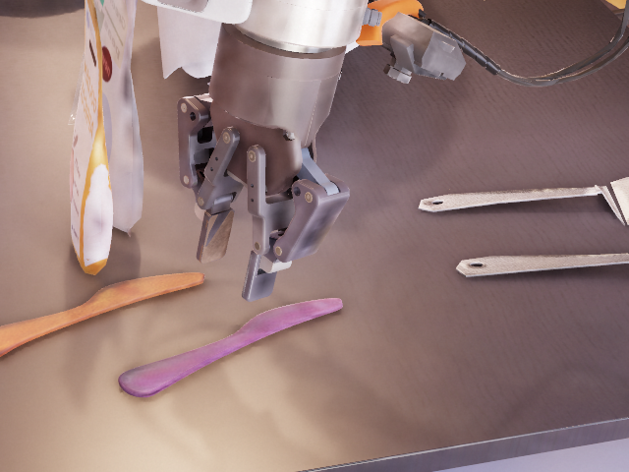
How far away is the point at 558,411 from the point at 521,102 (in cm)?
40.7

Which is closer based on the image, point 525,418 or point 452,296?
point 525,418

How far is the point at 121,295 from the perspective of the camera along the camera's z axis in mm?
841

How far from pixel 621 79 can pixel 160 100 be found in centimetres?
45.6

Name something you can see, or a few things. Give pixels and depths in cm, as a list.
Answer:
- orange knife (124, 292): 84.4 cm
- purple knife (170, 367): 78.7 cm
- snack pouch (88, 116): 79.3 cm

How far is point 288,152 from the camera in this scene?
0.695m

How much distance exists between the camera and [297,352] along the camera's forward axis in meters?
0.816

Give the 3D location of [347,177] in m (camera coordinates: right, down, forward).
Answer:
(0.028, -0.049, 0.992)

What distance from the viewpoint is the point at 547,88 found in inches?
44.94

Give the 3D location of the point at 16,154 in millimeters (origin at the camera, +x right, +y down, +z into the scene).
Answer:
(-248, -67, 980)

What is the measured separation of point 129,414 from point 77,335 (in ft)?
0.276

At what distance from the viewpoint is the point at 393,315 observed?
0.855 m

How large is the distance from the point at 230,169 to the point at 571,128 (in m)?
0.455

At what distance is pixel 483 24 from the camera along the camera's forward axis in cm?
124.0

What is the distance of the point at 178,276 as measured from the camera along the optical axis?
2.831 ft

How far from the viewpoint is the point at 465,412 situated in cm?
78.2

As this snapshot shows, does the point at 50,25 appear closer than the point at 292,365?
No

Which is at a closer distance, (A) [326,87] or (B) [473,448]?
(A) [326,87]
